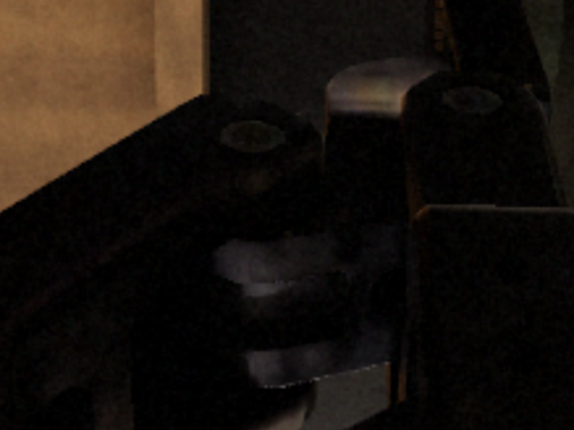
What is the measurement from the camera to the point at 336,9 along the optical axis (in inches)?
11.21

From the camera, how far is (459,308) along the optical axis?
9.7 centimetres

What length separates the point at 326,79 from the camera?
0.960 ft

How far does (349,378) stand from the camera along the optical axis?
33.1 centimetres

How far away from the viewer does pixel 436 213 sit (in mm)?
106

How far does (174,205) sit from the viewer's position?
0.11 meters

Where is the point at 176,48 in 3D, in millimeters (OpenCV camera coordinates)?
(-19, -28, 261)

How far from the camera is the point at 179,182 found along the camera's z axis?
0.12 m

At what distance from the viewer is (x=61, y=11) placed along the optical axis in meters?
0.28

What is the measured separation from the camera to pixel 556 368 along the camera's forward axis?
92 millimetres
